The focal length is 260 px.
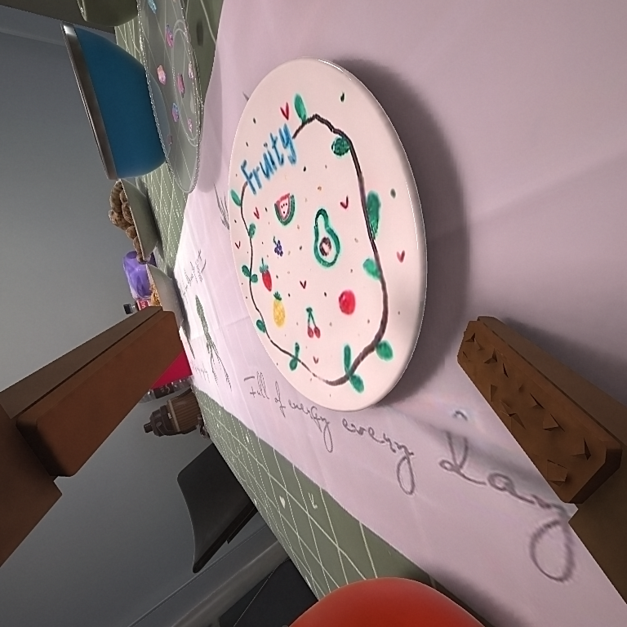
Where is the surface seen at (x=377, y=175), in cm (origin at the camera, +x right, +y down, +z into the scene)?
(1.8, -3.8, 7.2)

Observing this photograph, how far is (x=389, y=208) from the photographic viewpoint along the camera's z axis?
0.071 m

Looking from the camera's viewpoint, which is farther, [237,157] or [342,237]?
[237,157]

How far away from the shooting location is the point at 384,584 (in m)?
0.106

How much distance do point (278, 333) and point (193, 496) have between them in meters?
0.825

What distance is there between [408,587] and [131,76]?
40.5 centimetres

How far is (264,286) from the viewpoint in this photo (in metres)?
0.164

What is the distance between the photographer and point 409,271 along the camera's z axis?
6.9 cm

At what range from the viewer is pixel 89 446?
0.042m

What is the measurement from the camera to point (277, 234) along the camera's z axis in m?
0.137

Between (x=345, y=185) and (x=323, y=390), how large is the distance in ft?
0.295

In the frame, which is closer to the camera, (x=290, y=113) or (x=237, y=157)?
(x=290, y=113)

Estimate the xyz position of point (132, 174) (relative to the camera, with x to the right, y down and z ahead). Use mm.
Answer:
(-198, -152, 284)

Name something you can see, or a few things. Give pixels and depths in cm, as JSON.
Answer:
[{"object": "clear plate", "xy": [162, 67], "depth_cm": 21.9}, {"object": "white painted plate", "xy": [295, 258], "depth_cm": 12.9}, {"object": "blue bowl", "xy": [116, 101], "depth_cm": 23.0}, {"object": "brown bottle", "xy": [181, 406], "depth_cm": 86.7}]

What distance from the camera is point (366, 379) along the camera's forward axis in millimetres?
98

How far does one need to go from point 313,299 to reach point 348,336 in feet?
0.090

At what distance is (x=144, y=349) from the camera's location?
5.5 centimetres

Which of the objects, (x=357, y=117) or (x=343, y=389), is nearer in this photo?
(x=357, y=117)
